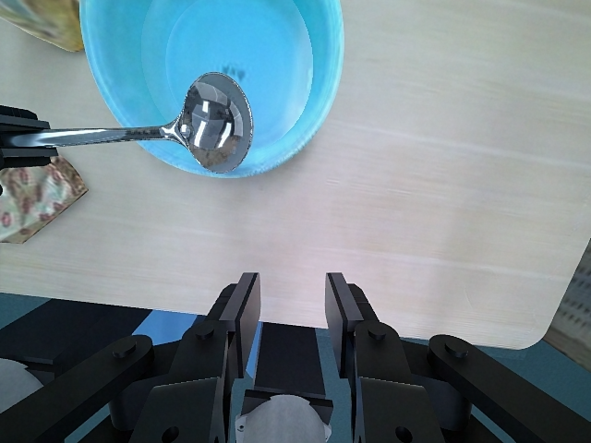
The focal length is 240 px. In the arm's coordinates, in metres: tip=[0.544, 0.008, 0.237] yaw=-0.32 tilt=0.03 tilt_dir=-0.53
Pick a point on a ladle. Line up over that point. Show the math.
Ladle: at (219, 143)
Where the gripper would land: (288, 199)
Gap right in the picture ~ -0.061 m
Gap up in the picture ~ 0.073 m
Picture right, in the arm's axes = (cos(yaw), sin(yaw)) = (cos(-0.32), sin(-0.32)) = (0.949, -0.315)
Picture up, in the arm's axes = (-sin(yaw), cos(yaw)) = (0.315, 0.949)
Move = gap right * picture right + gap up * picture up = -0.061 * (0.949, -0.315) + 0.073 * (0.315, 0.949) = (-0.035, 0.088) m
Target = tip + move = (0.544, 0.008) + (-0.035, 0.088) = (0.509, 0.096) m
Length of the move = sqrt((-0.035)**2 + 0.088**2) = 0.095 m
Lined up to begin with (within 0.02 m)? 0.095 >= 0.02, so no
